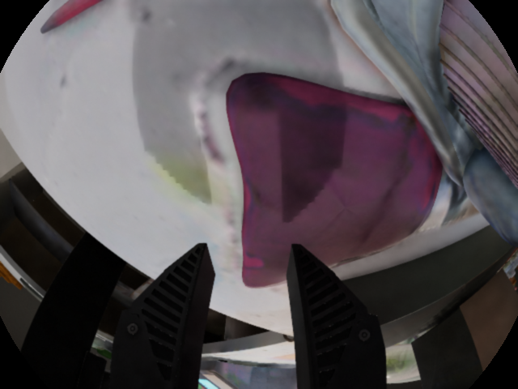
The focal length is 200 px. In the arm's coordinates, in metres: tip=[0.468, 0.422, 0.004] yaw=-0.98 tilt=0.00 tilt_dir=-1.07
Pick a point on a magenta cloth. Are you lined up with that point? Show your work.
Magenta cloth: pixel (320, 188)
Where the gripper would land: (251, 228)
Error right in the image ≈ 0.037 m
Error up in the image ≈ 0.030 m
Image right, in the arm's axes = (cos(yaw), sin(yaw)) = (cos(-0.98), sin(-0.98)) = (0.557, -0.830)
Image up, in the arm's axes = (-sin(yaw), cos(yaw)) = (0.830, 0.557)
Move = error right × image right + error up × image up = 0.037 × (0.557, -0.830) + 0.030 × (0.830, 0.557) = (0.046, -0.014) m
Goal = tip + move = (0.468, 0.422) + (0.046, -0.014) = (0.514, 0.408) m
Length of the move = √(0.046² + (-0.014)²) = 0.048 m
Lined up (within 0.02 m)? 0.048 ≥ 0.02, so no
